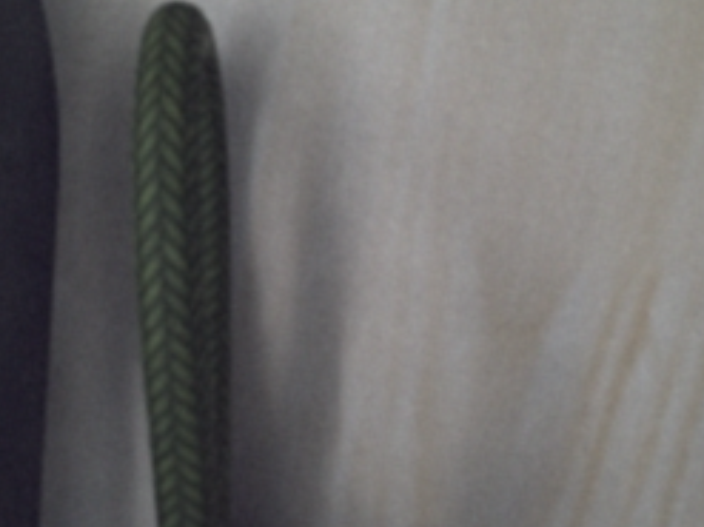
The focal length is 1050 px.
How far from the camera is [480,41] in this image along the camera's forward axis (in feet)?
0.441

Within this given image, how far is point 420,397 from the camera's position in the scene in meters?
0.134

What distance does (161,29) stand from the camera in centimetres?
11.3

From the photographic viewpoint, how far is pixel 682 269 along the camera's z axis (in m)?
0.130

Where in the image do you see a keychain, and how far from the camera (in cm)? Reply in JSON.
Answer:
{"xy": [189, 232], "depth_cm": 10.7}

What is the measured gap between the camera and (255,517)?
13.7cm

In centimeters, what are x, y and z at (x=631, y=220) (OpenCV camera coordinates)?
(3.4, -0.5, 13.1)

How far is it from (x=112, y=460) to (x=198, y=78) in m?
0.057

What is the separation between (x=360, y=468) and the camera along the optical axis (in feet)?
0.444

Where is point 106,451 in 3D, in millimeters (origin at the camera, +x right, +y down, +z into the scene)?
(-33, 25, 140)

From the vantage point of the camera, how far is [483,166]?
0.134 m

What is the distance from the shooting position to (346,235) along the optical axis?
13.6 cm
